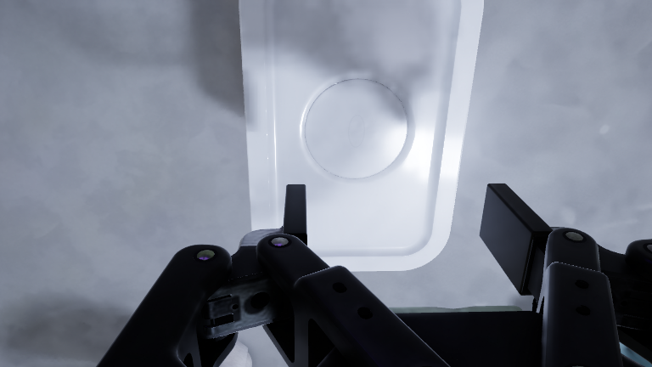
* **nearest to cam (the spot at pixel (387, 5)|the spot at pixel (635, 364)):** The spot at pixel (635, 364).
* **estimated depth of the spot at pixel (166, 315):** 9.2 cm.
* **distance camera to the spot at pixel (605, 186):** 41.9 cm.
* **nearer item, the spot at pixel (396, 329) vs the spot at pixel (47, 183):** The spot at pixel (396, 329).
* **range the spot at pixel (119, 276) to the spot at pixel (396, 329):** 41.5 cm.
